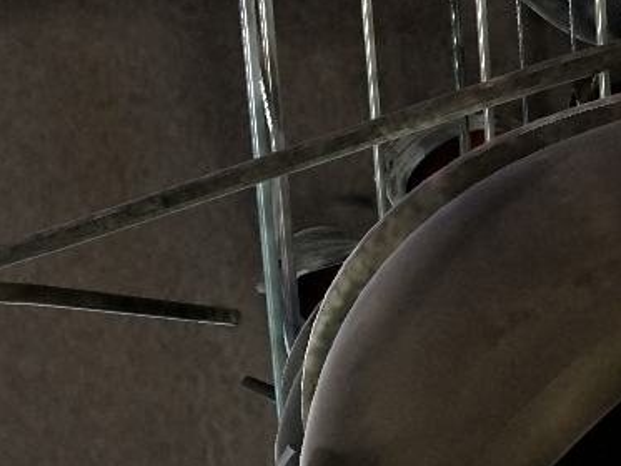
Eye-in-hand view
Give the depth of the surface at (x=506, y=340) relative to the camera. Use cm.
About 13.5cm.
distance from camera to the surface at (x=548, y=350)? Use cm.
About 13.0cm.
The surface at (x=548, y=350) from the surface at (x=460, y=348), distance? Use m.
About 0.011m.
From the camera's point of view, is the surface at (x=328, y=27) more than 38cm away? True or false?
True.
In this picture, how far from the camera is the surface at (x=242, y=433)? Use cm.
About 100.5cm.
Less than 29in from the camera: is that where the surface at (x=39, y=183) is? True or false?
False.
